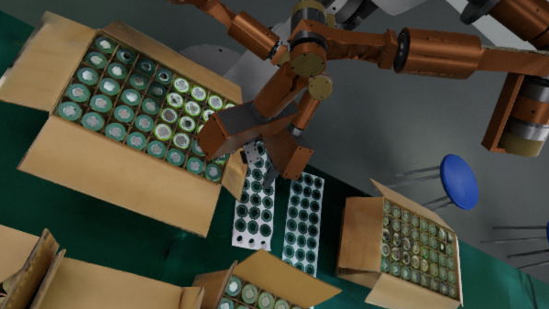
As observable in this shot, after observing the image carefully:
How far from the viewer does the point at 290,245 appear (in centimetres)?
89.2

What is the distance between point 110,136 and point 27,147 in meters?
0.191

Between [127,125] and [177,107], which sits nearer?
[127,125]

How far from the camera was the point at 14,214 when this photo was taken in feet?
2.034

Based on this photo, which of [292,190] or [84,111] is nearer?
[84,111]

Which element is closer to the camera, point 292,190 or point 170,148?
point 170,148

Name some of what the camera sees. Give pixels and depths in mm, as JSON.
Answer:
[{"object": "battery cells", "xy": [96, 57], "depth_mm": 628}]

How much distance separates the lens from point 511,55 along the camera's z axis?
460mm

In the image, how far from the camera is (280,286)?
640 mm

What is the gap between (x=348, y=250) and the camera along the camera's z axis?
871mm

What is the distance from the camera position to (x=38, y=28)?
0.627 m

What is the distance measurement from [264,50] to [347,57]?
28.7cm

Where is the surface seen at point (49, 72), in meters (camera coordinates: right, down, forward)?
(-0.365, -0.133, 0.588)

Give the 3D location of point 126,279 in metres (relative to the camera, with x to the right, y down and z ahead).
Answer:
(-0.217, 0.183, 0.532)

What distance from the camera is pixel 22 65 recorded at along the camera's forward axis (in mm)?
592

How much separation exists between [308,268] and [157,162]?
0.485 m

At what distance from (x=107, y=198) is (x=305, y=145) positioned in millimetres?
416

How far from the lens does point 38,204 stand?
642mm
